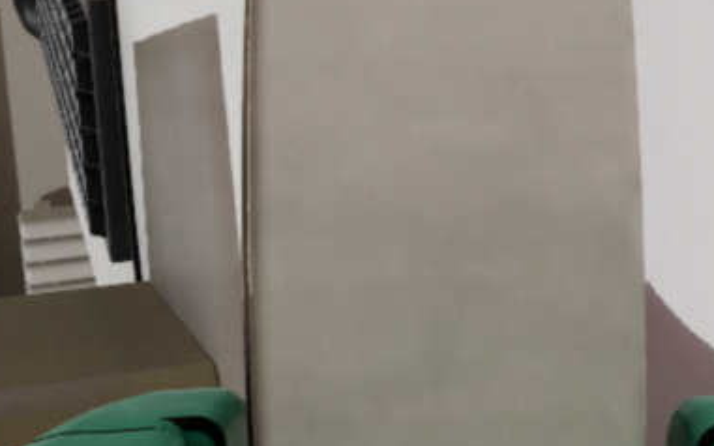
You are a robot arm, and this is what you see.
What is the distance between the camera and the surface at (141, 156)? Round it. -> 24 inches, roughly.
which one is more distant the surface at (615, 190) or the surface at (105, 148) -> Farther: the surface at (105, 148)
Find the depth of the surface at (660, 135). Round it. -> It's 5 inches away.
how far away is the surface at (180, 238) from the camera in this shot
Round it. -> The surface at (180, 238) sits about 19 inches away.
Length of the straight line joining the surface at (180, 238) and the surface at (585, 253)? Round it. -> ~17 inches
